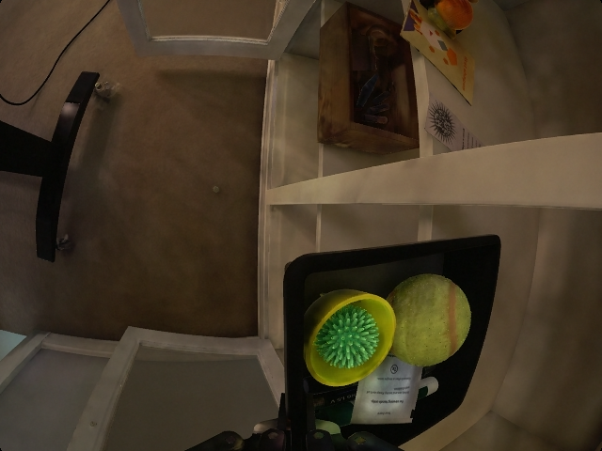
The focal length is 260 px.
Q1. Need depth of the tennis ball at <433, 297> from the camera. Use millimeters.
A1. 133 mm

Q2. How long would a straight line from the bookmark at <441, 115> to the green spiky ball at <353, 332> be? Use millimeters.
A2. 253 mm

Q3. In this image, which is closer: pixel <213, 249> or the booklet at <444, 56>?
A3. the booklet at <444, 56>

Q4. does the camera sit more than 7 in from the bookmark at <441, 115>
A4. yes

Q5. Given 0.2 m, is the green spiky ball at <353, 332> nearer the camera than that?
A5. yes

